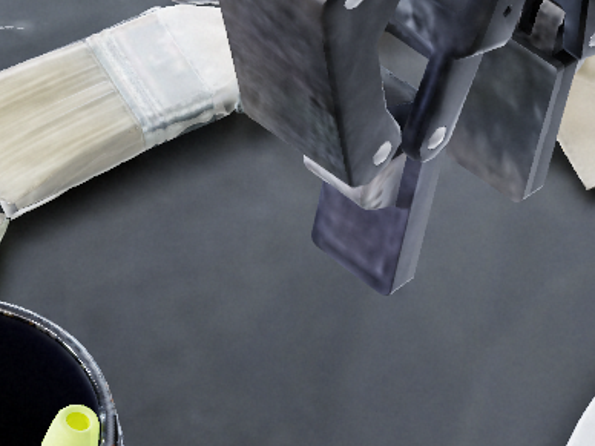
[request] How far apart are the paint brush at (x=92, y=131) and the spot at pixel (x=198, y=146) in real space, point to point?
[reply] 3.6 cm.
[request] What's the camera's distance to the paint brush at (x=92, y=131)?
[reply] 76.9 cm.
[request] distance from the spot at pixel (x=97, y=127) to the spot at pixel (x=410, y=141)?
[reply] 34.7 cm.
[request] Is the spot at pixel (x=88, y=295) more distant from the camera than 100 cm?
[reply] No.
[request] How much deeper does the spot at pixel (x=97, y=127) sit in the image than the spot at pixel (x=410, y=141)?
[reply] 33.6 cm.
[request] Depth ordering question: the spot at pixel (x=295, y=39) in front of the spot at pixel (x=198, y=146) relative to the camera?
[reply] Yes.
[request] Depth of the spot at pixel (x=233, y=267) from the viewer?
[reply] 74.1 cm.
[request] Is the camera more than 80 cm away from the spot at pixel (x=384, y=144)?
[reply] No.
